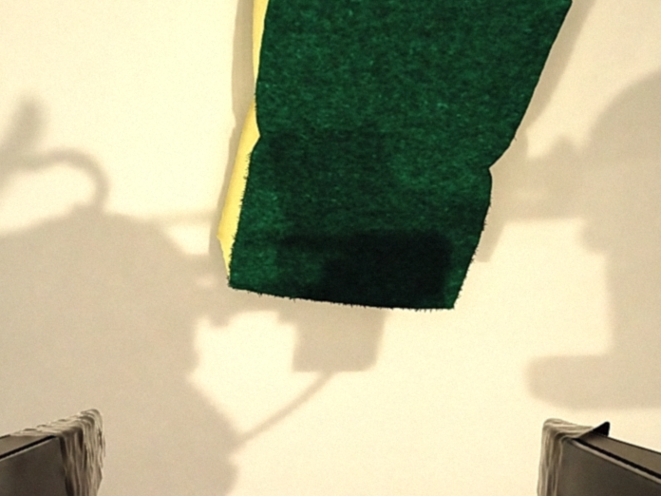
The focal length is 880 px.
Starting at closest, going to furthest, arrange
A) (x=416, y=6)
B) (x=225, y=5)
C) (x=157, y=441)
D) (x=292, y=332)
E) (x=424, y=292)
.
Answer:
(x=416, y=6) → (x=225, y=5) → (x=424, y=292) → (x=292, y=332) → (x=157, y=441)

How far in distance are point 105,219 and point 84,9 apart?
6.9 cm

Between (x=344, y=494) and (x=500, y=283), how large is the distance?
12.5cm

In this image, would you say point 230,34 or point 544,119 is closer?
point 230,34

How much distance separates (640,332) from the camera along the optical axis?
320 mm

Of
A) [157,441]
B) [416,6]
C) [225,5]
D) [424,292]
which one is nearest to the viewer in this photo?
[416,6]

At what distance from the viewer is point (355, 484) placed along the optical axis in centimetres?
36.4

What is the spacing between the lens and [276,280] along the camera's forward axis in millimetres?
251

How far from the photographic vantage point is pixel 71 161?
10.21 inches

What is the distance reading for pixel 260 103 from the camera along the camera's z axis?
219 millimetres

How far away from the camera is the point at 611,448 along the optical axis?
149 mm

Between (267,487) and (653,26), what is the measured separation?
230 millimetres

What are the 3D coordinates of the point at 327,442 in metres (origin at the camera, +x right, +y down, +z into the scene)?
(-0.001, 0.077, 0.347)

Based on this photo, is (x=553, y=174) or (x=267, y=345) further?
(x=267, y=345)

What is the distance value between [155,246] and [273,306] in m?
0.046

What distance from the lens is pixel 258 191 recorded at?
238mm

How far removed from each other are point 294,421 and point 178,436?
4.5 cm

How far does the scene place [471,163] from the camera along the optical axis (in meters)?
0.233

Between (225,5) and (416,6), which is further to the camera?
(225,5)

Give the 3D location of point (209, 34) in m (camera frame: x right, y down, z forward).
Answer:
(-0.033, -0.057, 0.238)

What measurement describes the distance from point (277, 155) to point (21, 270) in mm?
106

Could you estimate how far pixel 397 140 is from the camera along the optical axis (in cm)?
22.7

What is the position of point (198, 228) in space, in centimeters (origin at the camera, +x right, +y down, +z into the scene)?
(-4.2, -0.6, 27.8)
